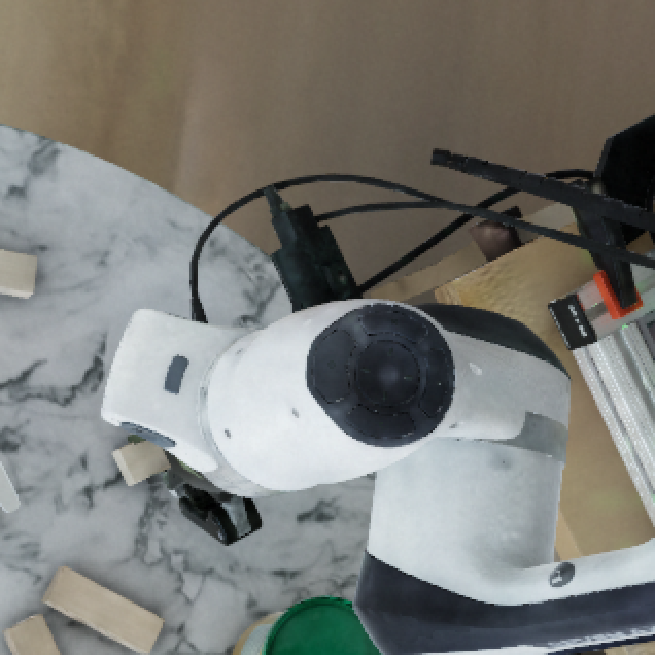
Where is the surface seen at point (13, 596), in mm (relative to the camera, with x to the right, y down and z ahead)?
(-198, 169, 1136)

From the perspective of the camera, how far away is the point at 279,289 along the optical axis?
49.03 inches

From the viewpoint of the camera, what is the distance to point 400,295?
5.231ft

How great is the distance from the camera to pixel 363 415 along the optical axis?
85.0cm

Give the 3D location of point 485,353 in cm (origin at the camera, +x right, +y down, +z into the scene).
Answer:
(7.7, 1.3, 90.8)

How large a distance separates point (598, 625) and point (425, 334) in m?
0.16

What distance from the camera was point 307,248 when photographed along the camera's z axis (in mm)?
1044

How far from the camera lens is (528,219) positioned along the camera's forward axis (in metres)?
1.39

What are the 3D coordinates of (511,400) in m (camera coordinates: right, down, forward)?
(0.091, 0.036, 0.909)

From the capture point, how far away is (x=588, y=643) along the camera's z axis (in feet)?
2.88

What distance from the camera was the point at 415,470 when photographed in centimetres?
91.5

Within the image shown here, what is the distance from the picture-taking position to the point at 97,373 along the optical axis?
118.4cm

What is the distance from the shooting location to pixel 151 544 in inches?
46.36
